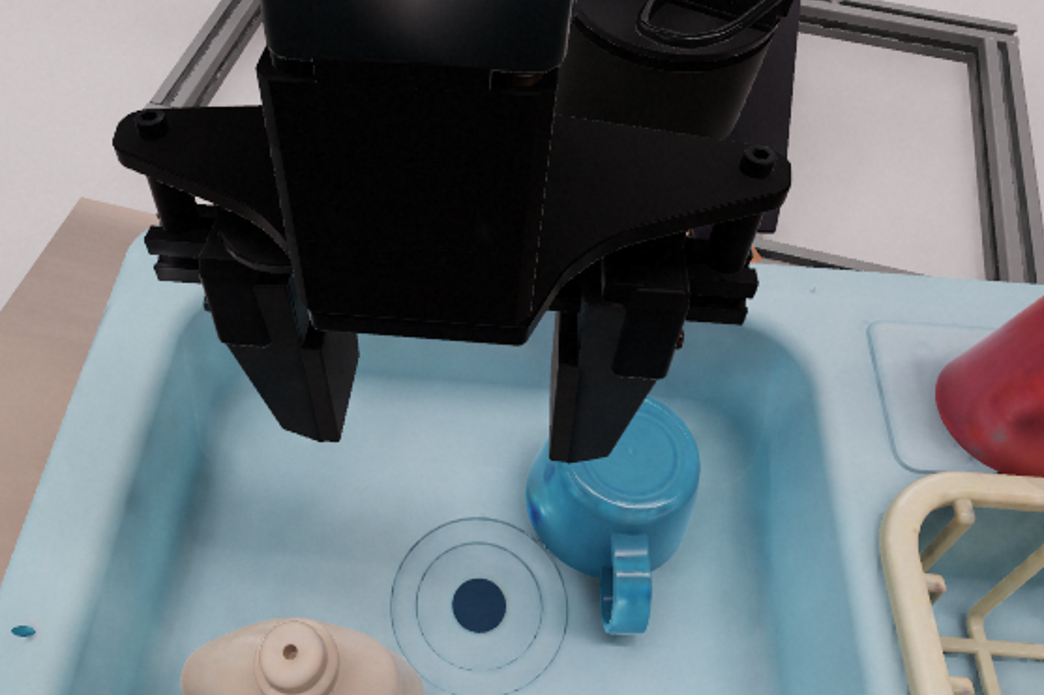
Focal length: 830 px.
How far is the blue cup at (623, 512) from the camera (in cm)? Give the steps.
Real size ≈ 5.4 cm
Opposite edges: (528, 473), (683, 537)
Size in the image = sqrt((683 - 528)^2 + (537 - 473)^2) = 168 px
Depth = focal length * real size / size in the image = 830 * 5.4 / 168 = 26.7 cm
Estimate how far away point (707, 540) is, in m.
0.288
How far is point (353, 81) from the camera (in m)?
0.078
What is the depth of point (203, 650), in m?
0.206
